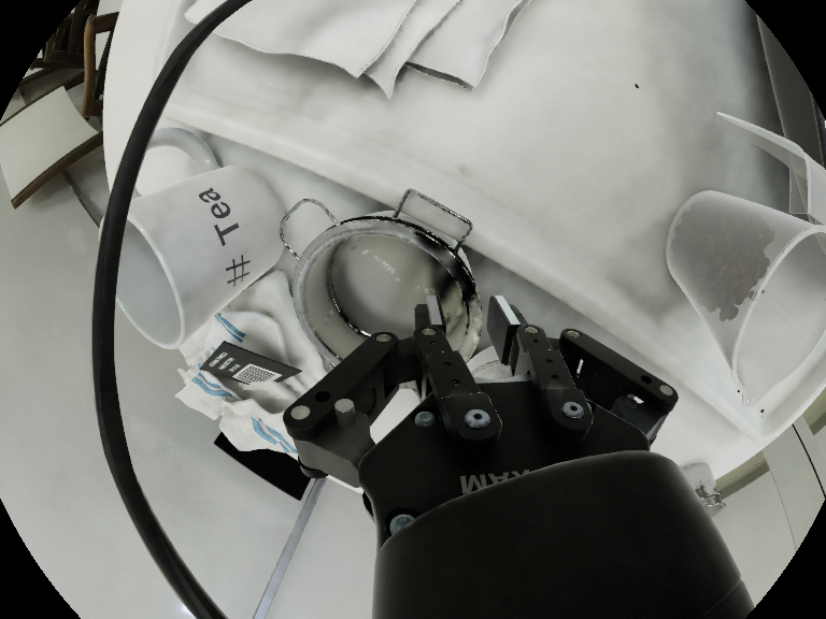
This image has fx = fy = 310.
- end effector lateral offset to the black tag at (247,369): Left: 0.151 meters.
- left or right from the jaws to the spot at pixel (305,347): Left.
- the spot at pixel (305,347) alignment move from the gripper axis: Left: 0.109 meters, then down: 0.051 meters.
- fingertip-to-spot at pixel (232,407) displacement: Left: 0.176 meters, then down: 0.094 meters, then forward: 0.012 meters.
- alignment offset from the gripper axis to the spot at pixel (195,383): Left: 0.235 meters, then down: 0.093 meters.
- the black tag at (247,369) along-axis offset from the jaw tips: 0.017 meters.
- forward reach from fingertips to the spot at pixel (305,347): 0.041 meters.
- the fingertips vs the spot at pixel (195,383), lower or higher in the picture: Higher.
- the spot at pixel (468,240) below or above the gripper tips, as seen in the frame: Above.
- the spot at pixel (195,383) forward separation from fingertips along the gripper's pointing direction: 0.037 meters.
